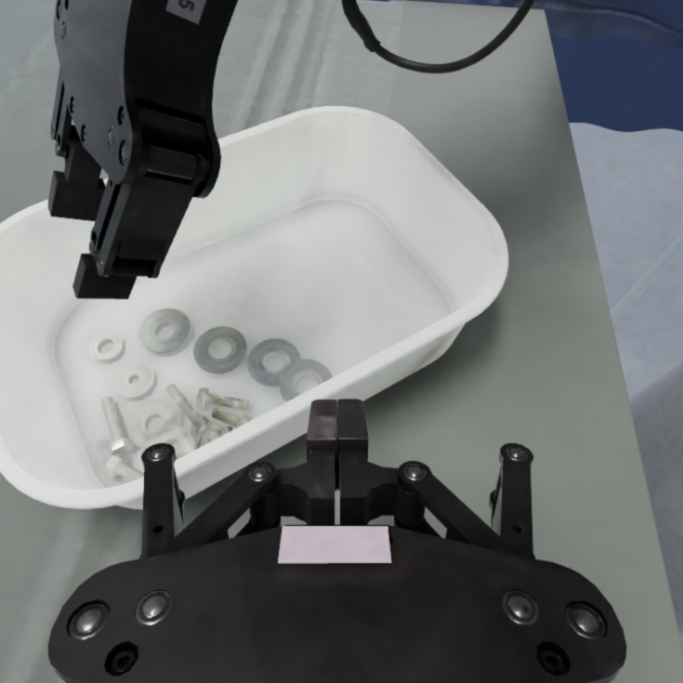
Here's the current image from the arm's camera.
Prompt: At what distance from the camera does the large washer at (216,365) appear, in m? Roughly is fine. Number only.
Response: 0.26

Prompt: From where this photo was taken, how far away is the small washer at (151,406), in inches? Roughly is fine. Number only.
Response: 10

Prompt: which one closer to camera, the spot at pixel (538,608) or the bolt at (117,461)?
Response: spot at pixel (538,608)

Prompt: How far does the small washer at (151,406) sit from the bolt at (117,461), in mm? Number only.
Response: 32

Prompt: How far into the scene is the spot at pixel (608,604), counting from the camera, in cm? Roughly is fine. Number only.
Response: 8

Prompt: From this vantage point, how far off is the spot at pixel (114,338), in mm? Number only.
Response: 264

